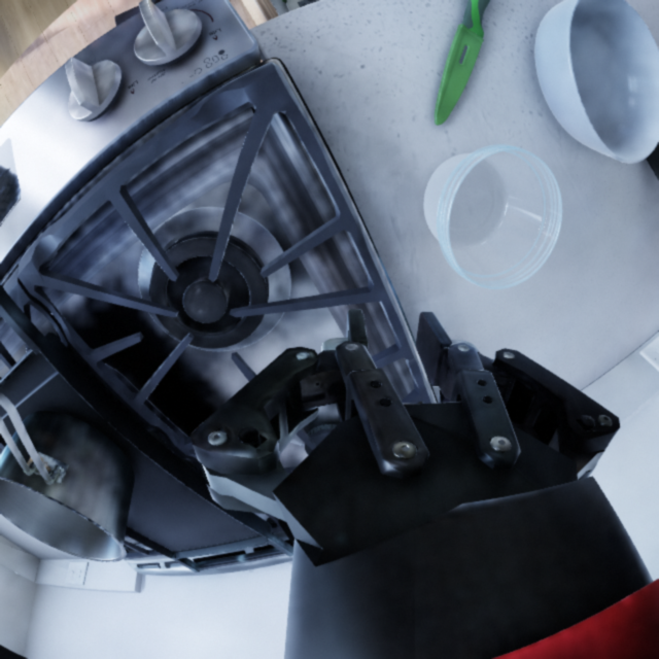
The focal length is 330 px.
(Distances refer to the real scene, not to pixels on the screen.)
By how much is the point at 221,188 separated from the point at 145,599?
33.77 inches

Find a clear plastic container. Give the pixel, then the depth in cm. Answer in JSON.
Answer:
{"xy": [509, 228], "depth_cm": 28.1}

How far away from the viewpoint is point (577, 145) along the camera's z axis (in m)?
0.252

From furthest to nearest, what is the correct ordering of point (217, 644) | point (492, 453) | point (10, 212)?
1. point (217, 644)
2. point (10, 212)
3. point (492, 453)

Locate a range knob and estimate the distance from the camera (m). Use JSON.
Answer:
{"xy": [158, 41], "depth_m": 0.137}

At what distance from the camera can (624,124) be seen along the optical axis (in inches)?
8.55

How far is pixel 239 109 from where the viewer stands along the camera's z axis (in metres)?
0.190

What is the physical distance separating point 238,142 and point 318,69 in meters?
0.089

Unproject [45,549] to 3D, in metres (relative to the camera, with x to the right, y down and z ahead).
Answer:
(-0.903, 0.700, 0.621)

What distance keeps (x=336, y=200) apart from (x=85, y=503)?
0.325 m

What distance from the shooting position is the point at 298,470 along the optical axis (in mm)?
79

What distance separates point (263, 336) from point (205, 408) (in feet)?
0.448

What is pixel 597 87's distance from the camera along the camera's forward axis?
207mm

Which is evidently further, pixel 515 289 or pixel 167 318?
pixel 515 289

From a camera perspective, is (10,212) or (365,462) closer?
(365,462)

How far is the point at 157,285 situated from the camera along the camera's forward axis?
0.901ft

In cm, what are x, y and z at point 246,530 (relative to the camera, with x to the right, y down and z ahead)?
(-11.9, 28.9, 41.1)

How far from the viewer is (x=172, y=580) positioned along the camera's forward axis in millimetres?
543

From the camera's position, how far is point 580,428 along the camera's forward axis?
79 millimetres

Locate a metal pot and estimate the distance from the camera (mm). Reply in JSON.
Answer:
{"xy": [45, 455], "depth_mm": 206}
